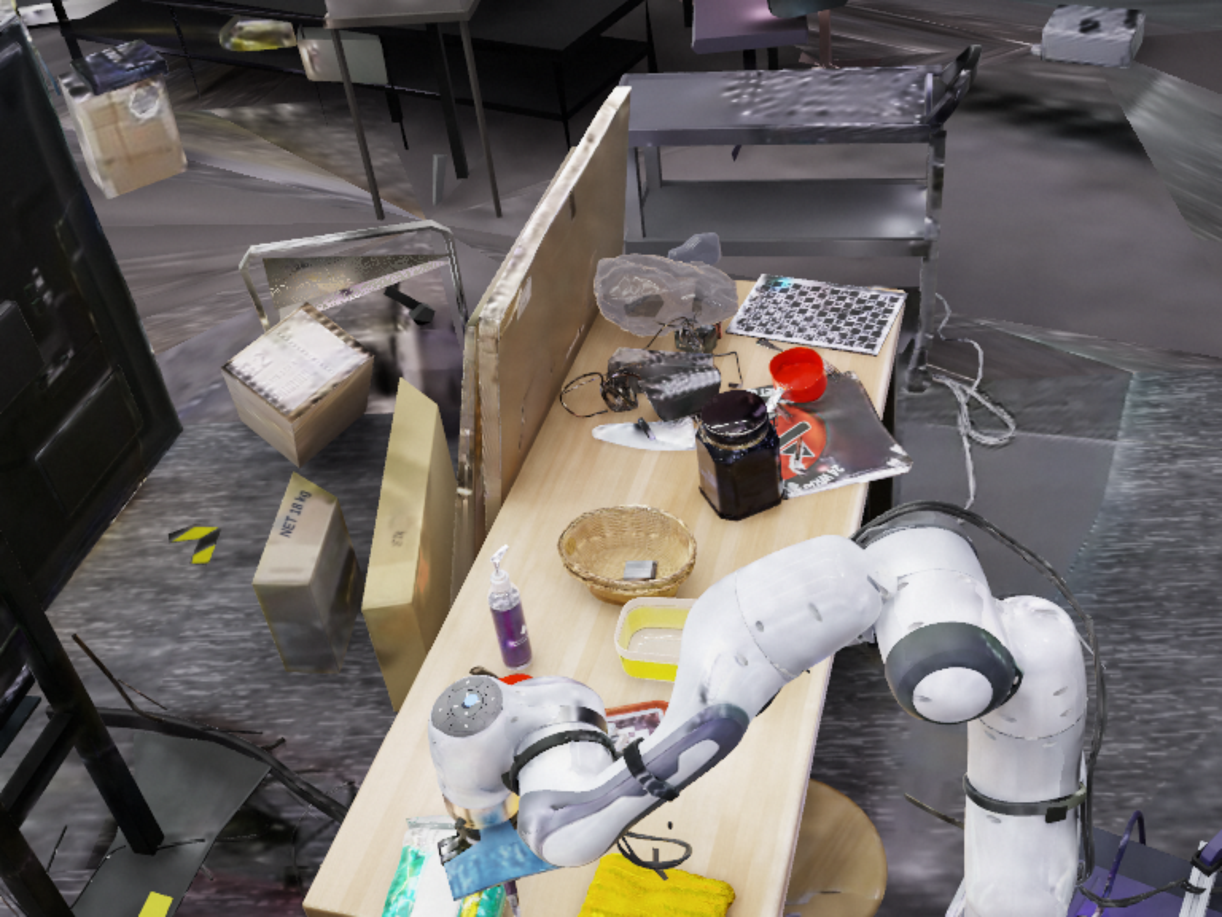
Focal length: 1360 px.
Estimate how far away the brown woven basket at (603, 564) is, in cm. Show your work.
Physical size ≈ 22.1 cm
Opposite edges: (556, 547), (696, 547)
Size in the image = 696 - 556 = 140 px
Distance from the camera = focal length · physical size / size in the image = 1360 · 22.1 / 140 = 214.7 cm
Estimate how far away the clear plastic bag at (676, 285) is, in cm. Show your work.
Physical size ≈ 26.5 cm
Opposite edges: (598, 306), (726, 273)
Size in the image = √((726 - 598)² + (306 - 273)²) = 132 px
Distance from the camera = focal length · physical size / size in the image = 1360 · 26.5 / 132 = 273.0 cm
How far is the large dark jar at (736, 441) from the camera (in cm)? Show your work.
Physical size ≈ 21.2 cm
Opposite edges: (731, 390), (745, 518)
Size in the image = √((745 - 731)² + (518 - 390)²) = 129 px
Distance from the camera = focal length · physical size / size in the image = 1360 · 21.2 / 129 = 223.5 cm
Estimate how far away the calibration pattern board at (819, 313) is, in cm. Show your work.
Physical size ≈ 30.1 cm
Opposite edges: (743, 302), (892, 325)
Size in the image = √((892 - 743)² + (325 - 302)²) = 151 px
Distance from the camera = focal length · physical size / size in the image = 1360 · 30.1 / 151 = 271.1 cm
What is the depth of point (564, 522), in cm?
227.4
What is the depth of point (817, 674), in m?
1.96
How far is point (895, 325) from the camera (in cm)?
260.6
